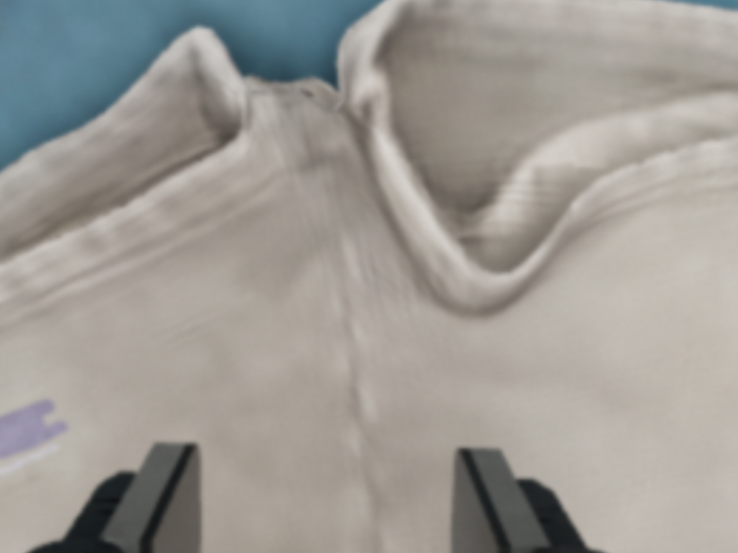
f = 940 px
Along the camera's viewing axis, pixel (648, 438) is 0.284 m out.
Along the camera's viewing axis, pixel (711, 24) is 0.269 m out.
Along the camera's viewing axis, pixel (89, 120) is 0.282 m out.
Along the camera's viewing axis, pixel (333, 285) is 0.275 m out.
